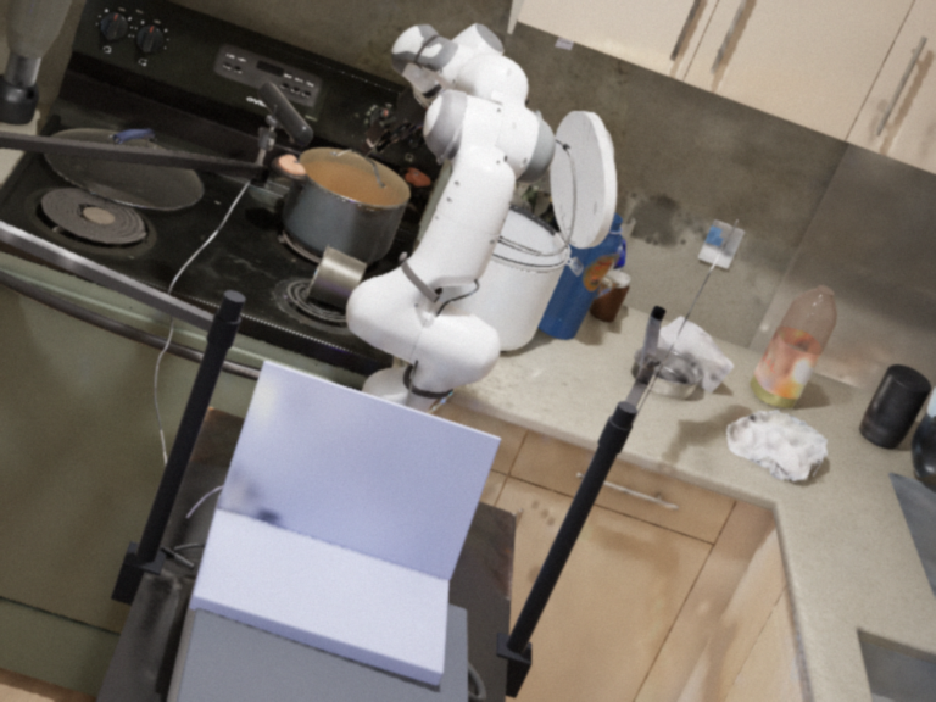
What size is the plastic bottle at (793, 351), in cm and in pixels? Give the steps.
Actual size ≈ 27.1 cm
Opposite edges: (766, 403), (827, 287)
Size in the image = sqrt((827 - 766)^2 + (403 - 287)^2) = 131 px
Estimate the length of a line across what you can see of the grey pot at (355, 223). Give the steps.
Actual size ≈ 22.0 cm
Opposite edges: (287, 196), (392, 242)
Size in the image = sqrt((392 - 287)^2 + (242 - 196)^2) = 115 px
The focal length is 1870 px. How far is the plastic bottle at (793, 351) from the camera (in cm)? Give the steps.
Depth = focal length * actual size / size in the image = 1870 * 27.1 / 131 = 386.8 cm
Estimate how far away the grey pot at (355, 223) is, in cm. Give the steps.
Depth = focal length * actual size / size in the image = 1870 * 22.0 / 115 = 357.7 cm
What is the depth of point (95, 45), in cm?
367.3
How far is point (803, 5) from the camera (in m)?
3.44
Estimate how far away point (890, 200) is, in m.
3.88
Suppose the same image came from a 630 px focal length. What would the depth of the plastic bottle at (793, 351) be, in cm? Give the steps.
Depth = focal length * actual size / size in the image = 630 * 27.1 / 131 = 130.3 cm
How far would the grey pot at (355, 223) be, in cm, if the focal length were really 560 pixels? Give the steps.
Depth = focal length * actual size / size in the image = 560 * 22.0 / 115 = 107.1 cm
